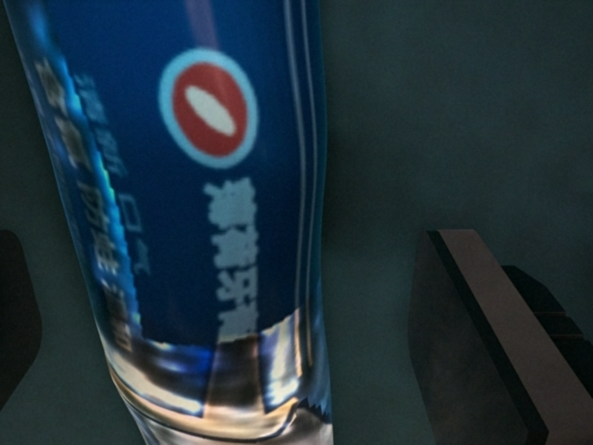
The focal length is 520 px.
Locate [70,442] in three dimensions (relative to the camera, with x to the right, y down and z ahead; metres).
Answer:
(-0.054, 0.052, 0.125)

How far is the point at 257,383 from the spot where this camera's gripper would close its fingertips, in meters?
0.014

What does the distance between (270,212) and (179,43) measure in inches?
0.85

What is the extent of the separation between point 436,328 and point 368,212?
37 millimetres

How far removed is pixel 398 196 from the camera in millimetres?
98

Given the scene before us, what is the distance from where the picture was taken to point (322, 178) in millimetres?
71

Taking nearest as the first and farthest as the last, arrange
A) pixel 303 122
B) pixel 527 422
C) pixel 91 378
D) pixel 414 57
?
pixel 527 422, pixel 303 122, pixel 414 57, pixel 91 378

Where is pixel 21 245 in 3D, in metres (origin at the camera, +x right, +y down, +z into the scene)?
(-0.040, 0.003, 0.075)

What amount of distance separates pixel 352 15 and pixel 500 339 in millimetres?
57

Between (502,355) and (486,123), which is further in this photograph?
(486,123)

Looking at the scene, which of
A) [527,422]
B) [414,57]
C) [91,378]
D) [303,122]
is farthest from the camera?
[91,378]

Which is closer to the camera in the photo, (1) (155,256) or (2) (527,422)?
(2) (527,422)

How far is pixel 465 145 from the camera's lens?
0.094 meters

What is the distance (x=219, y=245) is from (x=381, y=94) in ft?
0.145

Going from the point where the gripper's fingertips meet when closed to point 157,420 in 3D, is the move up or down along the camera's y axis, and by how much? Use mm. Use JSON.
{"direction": "down", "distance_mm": 22}

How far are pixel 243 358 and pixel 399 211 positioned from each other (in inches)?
1.70

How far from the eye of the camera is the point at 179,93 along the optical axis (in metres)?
0.052

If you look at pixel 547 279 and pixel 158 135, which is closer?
pixel 158 135

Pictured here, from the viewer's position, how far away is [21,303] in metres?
0.075

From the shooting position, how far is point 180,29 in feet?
0.161

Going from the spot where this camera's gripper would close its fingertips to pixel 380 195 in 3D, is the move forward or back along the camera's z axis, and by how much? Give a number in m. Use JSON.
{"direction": "forward", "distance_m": 0.022}

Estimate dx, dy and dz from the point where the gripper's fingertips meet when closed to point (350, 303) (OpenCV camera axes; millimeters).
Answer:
(22, 6, 32)

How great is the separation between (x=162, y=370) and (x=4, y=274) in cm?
2.5

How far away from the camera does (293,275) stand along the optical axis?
0.071 m

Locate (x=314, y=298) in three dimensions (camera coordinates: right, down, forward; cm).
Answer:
(0.3, 1.2, 8.0)

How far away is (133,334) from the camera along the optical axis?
71 millimetres

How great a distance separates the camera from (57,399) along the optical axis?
0.389 ft
